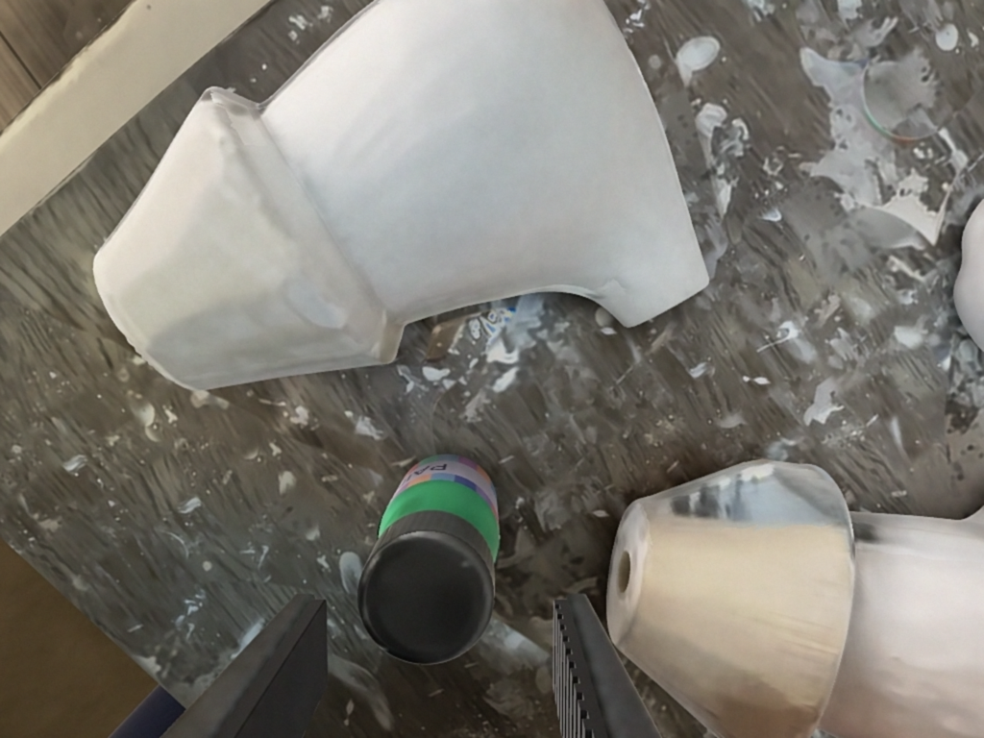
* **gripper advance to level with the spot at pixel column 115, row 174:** 9 centimetres
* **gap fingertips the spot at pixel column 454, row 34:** 14 centimetres
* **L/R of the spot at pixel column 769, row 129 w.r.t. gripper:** Right
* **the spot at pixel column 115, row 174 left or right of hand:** Left
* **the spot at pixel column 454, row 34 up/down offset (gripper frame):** Up: 14 centimetres
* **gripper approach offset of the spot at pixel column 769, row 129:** 10 centimetres
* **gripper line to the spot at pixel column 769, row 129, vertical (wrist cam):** Up: 15 centimetres
